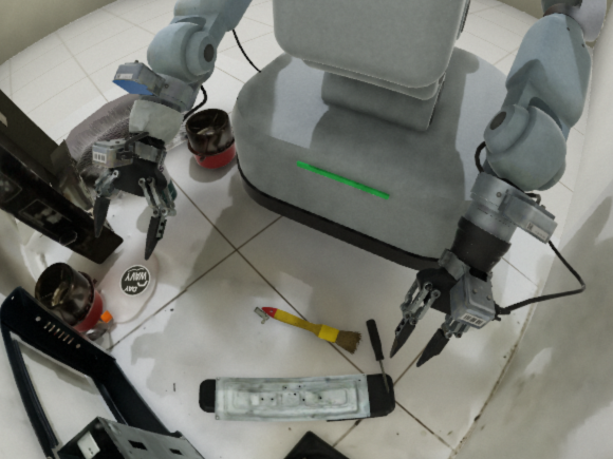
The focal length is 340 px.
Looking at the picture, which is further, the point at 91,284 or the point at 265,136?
the point at 91,284

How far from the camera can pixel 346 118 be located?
53.7 centimetres

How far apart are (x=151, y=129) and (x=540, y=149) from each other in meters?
0.445

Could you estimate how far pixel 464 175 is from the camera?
0.475 meters

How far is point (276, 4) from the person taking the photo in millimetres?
313

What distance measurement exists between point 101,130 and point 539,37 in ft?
3.750

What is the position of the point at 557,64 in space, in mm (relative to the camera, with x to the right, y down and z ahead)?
(299, -195, 293)

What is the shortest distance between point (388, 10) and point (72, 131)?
1173mm

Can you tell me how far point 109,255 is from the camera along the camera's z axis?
0.693 m

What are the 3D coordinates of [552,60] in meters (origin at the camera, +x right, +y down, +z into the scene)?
(0.290, -0.198, 0.292)

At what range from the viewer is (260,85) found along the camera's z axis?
60.7cm

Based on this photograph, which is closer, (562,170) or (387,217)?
(562,170)

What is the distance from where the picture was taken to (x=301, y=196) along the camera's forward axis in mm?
615

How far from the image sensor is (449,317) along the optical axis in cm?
39.4

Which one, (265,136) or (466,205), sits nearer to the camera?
(466,205)

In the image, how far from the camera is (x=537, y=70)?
295 millimetres

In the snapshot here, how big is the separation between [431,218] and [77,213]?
643 mm

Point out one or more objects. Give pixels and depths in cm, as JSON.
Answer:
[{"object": "black red cylinder", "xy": [204, 127], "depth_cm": 85.8}, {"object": "black handled screwdriver", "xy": [371, 332], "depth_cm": 59.2}, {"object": "silver metal plate", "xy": [337, 397], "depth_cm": 53.2}, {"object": "yellow brush", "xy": [349, 339], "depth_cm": 58.9}, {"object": "black long cover panel", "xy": [383, 404], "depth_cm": 52.5}]
